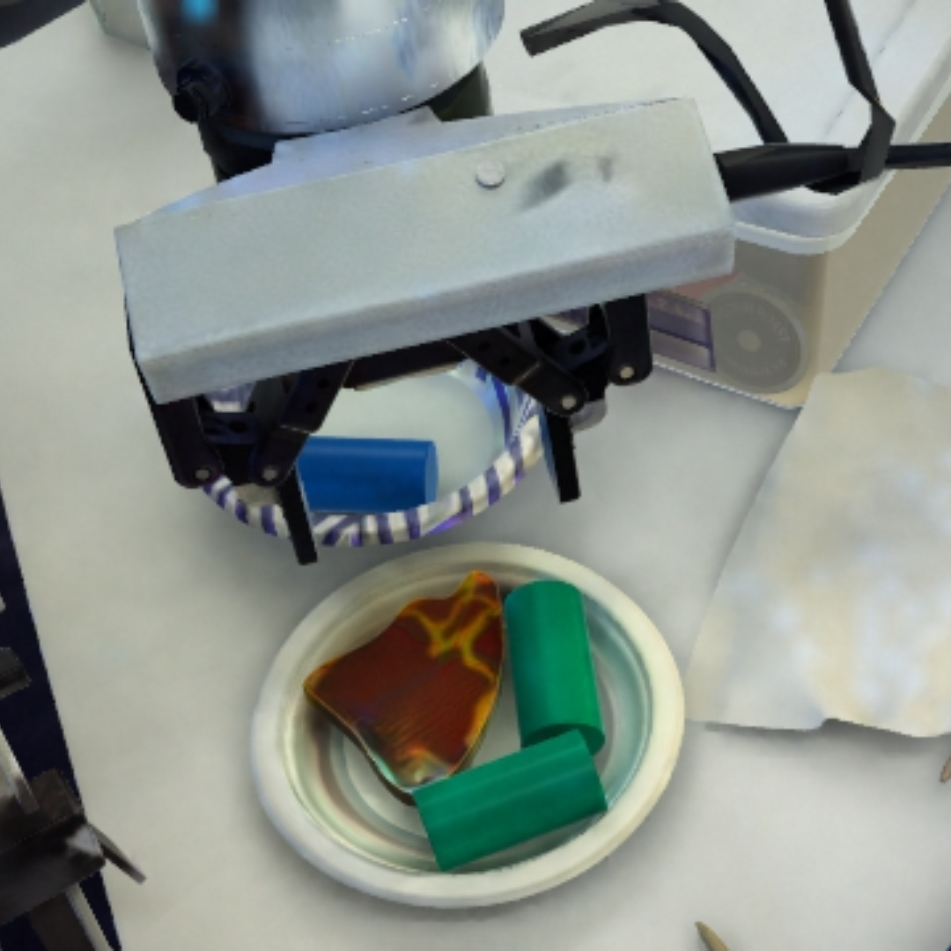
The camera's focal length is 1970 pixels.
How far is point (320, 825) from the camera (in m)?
0.666
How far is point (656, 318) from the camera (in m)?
0.777
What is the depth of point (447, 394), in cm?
81.0
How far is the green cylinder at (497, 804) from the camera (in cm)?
64.9
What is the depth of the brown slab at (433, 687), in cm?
72.5
